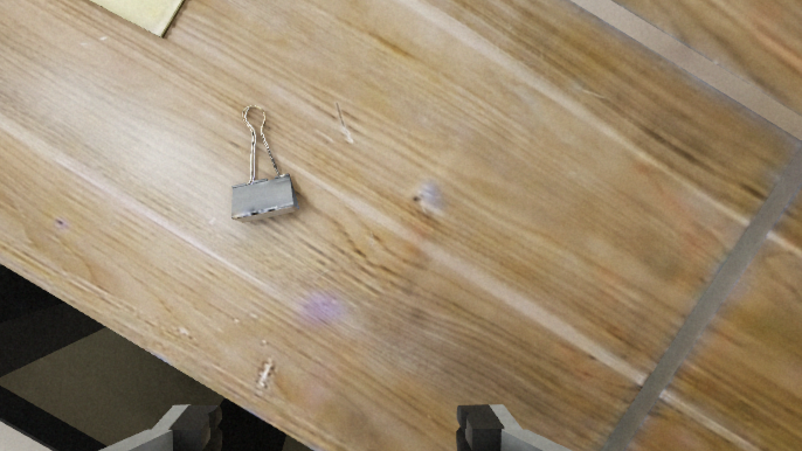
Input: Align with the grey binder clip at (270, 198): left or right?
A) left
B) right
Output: A
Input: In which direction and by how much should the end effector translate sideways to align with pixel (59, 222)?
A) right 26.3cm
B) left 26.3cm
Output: B
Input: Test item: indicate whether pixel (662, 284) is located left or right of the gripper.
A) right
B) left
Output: A
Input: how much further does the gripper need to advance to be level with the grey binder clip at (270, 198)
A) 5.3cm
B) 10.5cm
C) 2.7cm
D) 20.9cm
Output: D
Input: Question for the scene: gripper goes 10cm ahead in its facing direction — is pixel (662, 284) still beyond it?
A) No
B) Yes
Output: B
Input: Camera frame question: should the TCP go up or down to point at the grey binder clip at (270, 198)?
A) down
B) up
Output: B
